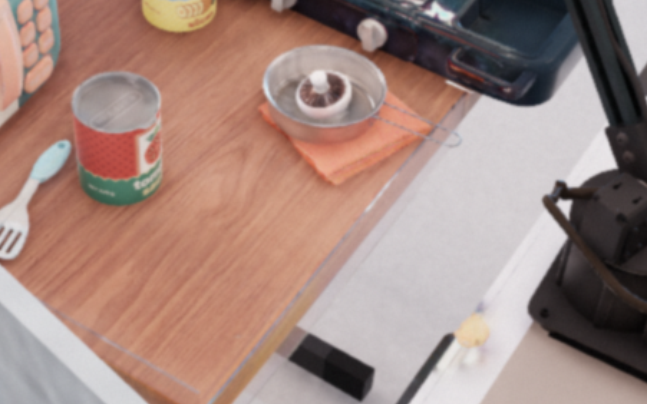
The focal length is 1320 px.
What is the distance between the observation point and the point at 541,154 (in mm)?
2107

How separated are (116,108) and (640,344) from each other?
0.413 metres

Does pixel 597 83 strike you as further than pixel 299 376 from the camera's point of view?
No

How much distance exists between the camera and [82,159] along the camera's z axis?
3.240ft

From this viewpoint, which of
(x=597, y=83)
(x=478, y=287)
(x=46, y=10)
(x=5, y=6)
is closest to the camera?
(x=597, y=83)

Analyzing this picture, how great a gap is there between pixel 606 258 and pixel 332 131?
0.870ft

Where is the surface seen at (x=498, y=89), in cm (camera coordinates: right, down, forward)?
(14.2, -9.1, 107.6)

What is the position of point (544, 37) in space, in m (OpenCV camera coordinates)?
(0.193, -0.143, 1.158)

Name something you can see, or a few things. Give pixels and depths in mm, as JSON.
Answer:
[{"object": "tomato sauce can", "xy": [102, 122], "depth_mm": 966}, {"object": "silver metal pan", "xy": [345, 131], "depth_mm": 1042}]

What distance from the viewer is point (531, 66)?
3.565ft

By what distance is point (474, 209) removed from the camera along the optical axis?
6.610ft

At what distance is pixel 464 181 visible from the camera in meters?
2.054

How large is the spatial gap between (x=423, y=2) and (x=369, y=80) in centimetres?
9.9

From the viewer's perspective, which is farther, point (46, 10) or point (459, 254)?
point (459, 254)

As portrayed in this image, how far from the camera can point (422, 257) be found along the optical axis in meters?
1.943

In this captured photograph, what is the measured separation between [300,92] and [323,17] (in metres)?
0.120

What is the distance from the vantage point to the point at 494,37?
1154 mm

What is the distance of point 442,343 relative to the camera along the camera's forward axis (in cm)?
95.0
